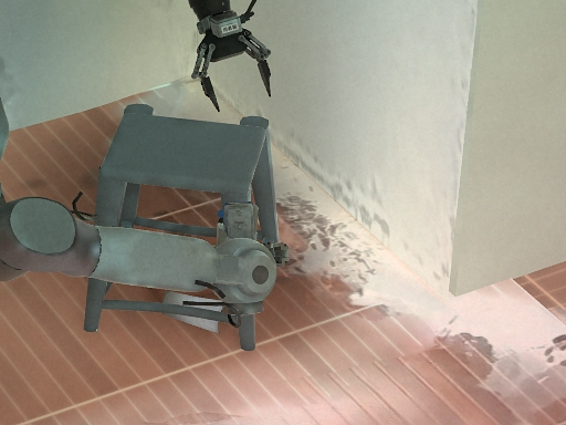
The surface at (134,219) sits 3.62 meters from the camera.
The blue-grey stool located at (229,174) lies at roughly 3.29 meters from the camera.
From the blue-grey stool located at (229,174) to the surface at (33,240) it is 0.64 meters.
From the lens, the surface at (212,236) is about 3.60 meters away.
Comparing the surface at (33,240) with the surface at (222,131), the object at greater depth is the surface at (222,131).
The surface at (190,314) lies at roughly 3.41 meters from the camera.
In camera coordinates, the surface at (152,260) has a depth of 2.83 meters.
From the viewpoint of this photo, the surface at (91,255) is 2.79 meters away.
